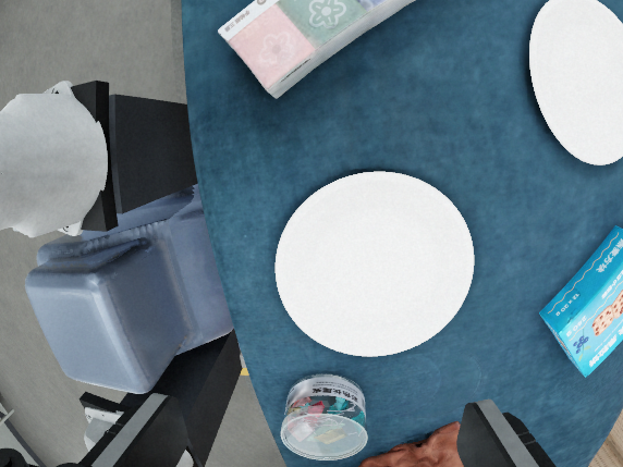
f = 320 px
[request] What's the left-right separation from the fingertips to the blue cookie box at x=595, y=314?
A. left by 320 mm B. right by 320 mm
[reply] B
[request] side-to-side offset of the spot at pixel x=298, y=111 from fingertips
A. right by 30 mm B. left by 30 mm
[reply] B
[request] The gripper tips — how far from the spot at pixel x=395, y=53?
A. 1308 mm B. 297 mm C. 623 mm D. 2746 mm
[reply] B
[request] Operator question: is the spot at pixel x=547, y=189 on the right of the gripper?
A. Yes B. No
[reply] A
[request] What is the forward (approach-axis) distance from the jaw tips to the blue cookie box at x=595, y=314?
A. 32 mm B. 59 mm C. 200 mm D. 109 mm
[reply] C
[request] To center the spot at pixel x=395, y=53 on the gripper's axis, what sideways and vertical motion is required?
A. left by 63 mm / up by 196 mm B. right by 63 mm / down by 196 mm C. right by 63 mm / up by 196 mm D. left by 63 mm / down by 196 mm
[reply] C
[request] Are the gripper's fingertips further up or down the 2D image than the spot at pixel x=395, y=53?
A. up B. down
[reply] B
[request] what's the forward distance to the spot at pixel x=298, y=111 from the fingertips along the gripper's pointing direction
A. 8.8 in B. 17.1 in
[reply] A
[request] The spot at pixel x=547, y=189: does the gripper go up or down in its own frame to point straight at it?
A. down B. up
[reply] B
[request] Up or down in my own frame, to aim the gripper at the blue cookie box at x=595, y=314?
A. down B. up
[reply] A
